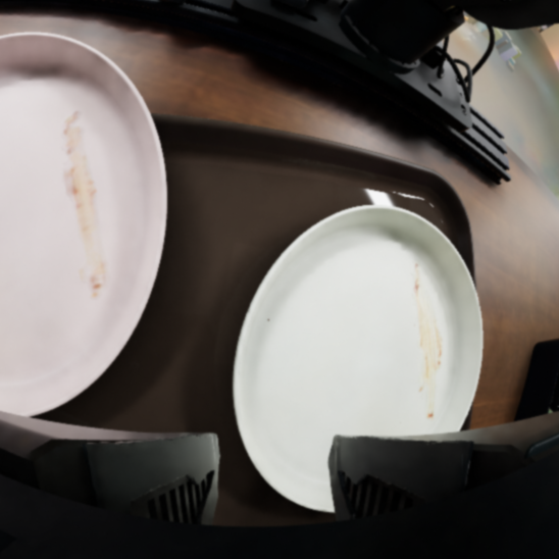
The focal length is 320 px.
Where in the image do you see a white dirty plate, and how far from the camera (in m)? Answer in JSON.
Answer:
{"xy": [331, 338], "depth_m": 0.173}

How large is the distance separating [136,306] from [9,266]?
6.9 centimetres

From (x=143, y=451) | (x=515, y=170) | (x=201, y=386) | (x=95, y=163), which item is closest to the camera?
(x=143, y=451)

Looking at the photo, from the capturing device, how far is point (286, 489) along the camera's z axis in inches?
5.57

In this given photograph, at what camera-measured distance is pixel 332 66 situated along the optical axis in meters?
0.18

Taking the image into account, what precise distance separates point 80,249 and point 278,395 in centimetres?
12.2

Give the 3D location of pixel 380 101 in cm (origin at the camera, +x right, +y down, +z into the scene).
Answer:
(7.9, -13.4, 20.6)

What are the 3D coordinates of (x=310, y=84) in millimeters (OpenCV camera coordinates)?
(23, -135, 190)

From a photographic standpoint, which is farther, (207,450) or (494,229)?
(494,229)

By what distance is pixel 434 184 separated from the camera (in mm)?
211

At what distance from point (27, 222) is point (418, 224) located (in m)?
0.22

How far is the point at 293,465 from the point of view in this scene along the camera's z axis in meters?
0.16

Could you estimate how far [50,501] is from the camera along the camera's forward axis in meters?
0.01

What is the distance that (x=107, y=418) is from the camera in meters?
0.13

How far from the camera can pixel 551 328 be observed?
0.32 meters

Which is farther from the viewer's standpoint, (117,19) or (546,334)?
(546,334)

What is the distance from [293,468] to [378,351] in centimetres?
8.7

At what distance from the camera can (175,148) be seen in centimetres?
14.8
